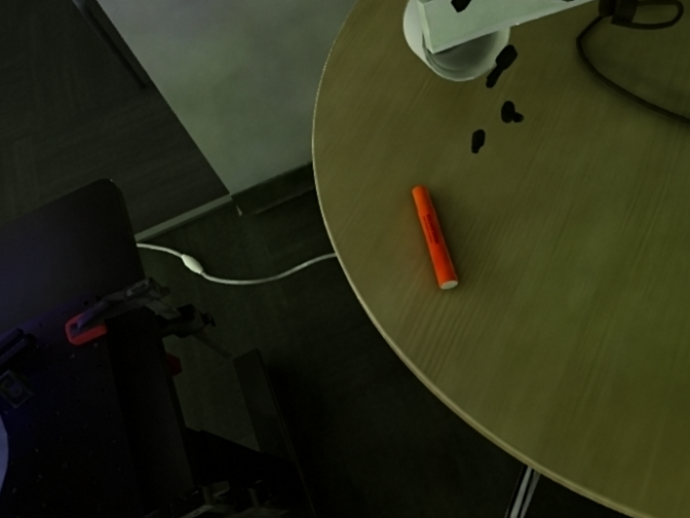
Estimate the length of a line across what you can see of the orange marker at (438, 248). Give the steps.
True size ≈ 9.0 cm
Opposite edges: (426, 206), (450, 287)
Apparent size = √((450 − 426)² + (287 − 206)²) = 84 px
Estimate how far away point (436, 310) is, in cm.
54.6
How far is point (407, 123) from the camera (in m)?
0.654
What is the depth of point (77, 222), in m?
0.656
